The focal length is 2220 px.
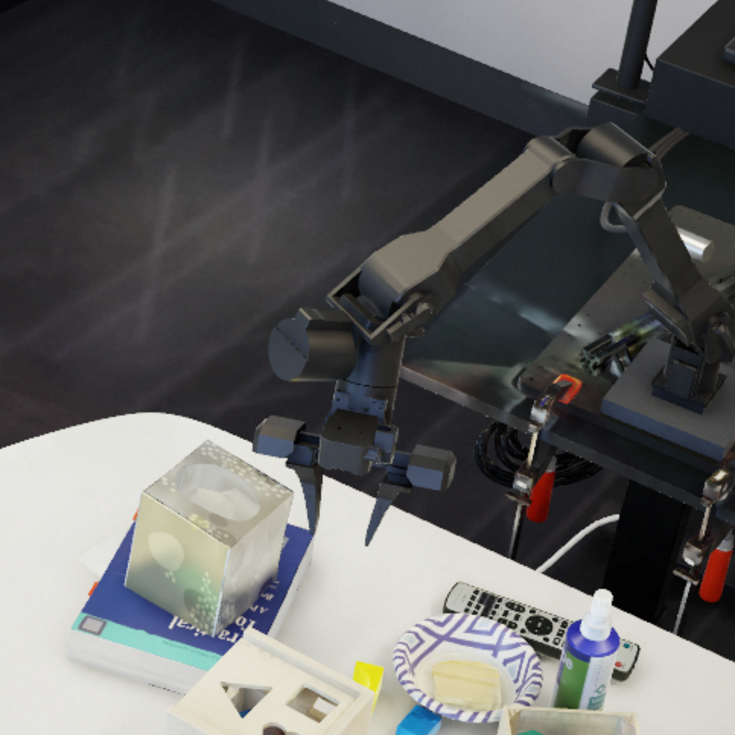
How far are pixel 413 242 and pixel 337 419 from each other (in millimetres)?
177

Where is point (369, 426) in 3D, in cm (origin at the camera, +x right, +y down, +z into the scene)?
(0.1, 5.4, 203.0)

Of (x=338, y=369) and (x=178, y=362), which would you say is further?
(x=178, y=362)

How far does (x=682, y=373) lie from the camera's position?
2343 mm

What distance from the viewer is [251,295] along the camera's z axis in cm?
407.2

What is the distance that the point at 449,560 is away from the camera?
7.883 feet

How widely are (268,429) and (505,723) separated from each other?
365 millimetres

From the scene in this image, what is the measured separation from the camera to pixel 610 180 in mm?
2063

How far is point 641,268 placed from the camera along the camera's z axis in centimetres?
261.7

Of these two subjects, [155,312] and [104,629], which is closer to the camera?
[104,629]

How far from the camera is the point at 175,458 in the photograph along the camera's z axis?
2.485 meters

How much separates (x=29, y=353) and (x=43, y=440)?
54.71 inches

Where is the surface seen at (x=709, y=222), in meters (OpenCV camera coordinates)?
(0.418, -0.177, 2.717)

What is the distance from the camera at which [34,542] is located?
234.4 centimetres

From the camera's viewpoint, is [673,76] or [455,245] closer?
[455,245]

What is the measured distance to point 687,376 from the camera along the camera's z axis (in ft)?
7.683

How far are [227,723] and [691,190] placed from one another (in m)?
1.109
